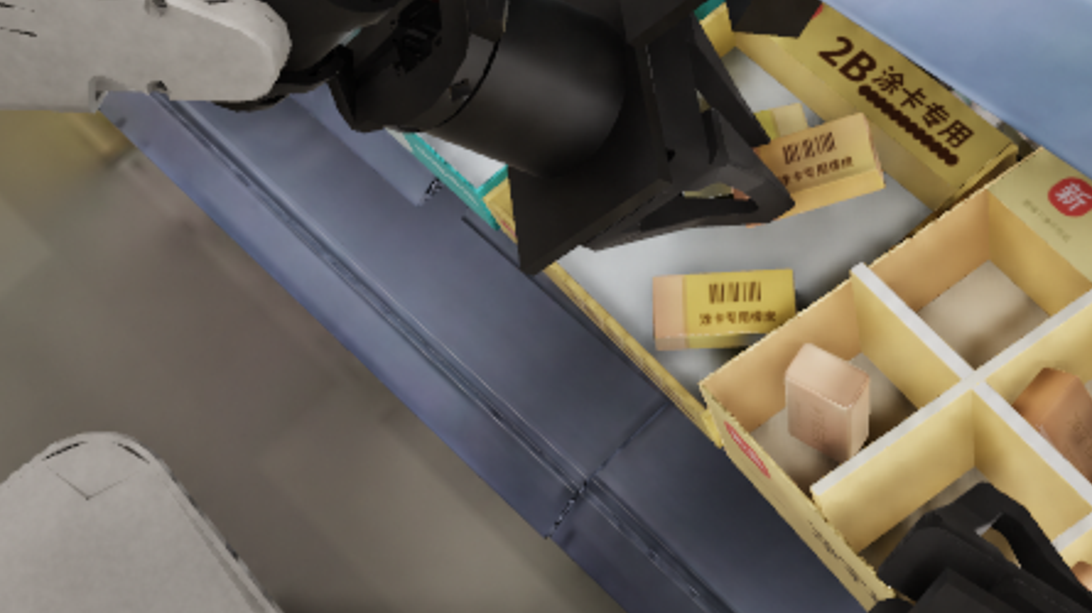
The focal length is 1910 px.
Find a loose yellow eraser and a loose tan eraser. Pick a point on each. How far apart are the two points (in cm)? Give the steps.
Loose yellow eraser: at (835, 172), depth ≈ 67.4 cm
Loose tan eraser: at (838, 400), depth ≈ 62.5 cm
Offset in the image plane ≈ 7.4 cm
Depth offset = 67.4 − 62.5 = 4.9 cm
Straight-line distance = √(offset in the image plane² + depth offset²) = √(7.4² + 4.9²) = 8.9 cm
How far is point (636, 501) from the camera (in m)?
1.07
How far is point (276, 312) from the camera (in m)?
1.32
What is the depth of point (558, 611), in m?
1.17
